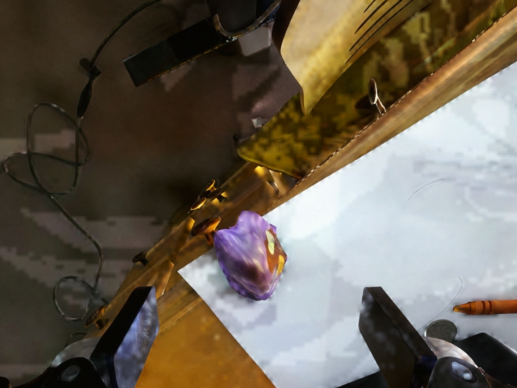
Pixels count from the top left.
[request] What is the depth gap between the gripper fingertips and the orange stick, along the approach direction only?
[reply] 67 mm
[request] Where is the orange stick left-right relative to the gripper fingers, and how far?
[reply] 185 mm right
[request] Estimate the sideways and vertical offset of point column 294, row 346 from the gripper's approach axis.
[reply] 34 mm right, 103 mm down
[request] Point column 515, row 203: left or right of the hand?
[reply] Right
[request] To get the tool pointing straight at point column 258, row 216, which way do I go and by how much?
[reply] 3 mm right, 13 mm up
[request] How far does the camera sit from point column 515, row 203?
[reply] 193 mm
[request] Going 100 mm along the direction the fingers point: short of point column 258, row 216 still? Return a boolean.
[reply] False
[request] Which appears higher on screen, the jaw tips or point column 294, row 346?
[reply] The jaw tips
